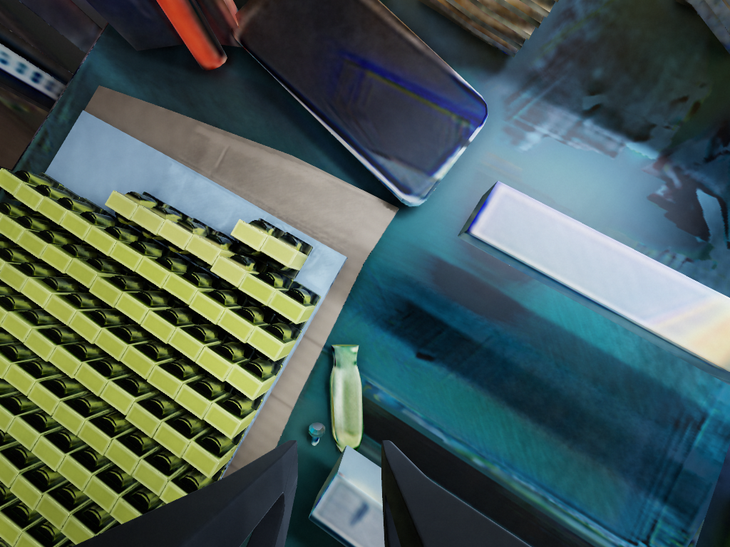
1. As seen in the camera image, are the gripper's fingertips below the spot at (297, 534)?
No.
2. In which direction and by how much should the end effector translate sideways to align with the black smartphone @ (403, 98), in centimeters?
3 cm right.
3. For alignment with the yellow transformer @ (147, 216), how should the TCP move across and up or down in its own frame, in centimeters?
12 cm left and 9 cm up.
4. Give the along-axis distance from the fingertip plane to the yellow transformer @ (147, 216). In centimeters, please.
Roughly 8 cm.
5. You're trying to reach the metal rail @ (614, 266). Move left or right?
Right.
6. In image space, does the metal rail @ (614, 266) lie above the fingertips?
Yes.
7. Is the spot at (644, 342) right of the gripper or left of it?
Right.
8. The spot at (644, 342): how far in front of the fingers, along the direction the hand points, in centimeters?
Roughly 7 cm.
